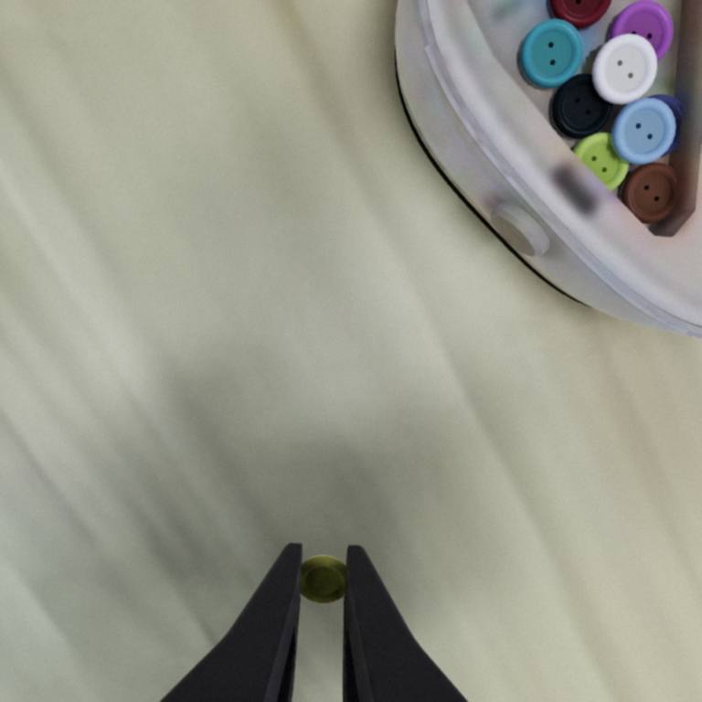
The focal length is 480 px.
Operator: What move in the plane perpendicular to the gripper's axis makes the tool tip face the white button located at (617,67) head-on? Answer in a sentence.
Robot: Centering the claw on the white button located at (617,67) means moving it 5.4 centimeters right and 9.6 centimeters up.
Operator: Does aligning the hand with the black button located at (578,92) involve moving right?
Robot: yes
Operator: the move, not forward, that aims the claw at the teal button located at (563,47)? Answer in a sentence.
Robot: In the plane normal to the approach direction, the tool must move to align with the teal button located at (563,47) by 4.5 centimeters right and 10.0 centimeters up.
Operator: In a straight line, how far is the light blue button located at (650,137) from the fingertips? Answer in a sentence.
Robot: The gap between the jaw tips and the light blue button located at (650,137) is about 10.6 centimeters.
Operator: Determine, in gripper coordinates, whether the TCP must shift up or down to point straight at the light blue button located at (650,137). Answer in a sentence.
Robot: To aim directly at the light blue button located at (650,137), the end effector must shift, in its own frame, up.
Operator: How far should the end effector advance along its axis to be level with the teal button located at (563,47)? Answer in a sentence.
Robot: The forward distance from the fingertips along the gripper's axis to the teal button located at (563,47) is 2.3 centimeters.
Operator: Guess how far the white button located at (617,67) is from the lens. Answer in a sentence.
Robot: Looking through the camera, the white button located at (617,67) is about 8.6 centimeters away.
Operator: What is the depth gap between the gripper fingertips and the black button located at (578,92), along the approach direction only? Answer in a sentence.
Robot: To be level with the black button located at (578,92), the gripper must still advance 2.2 centimeters.
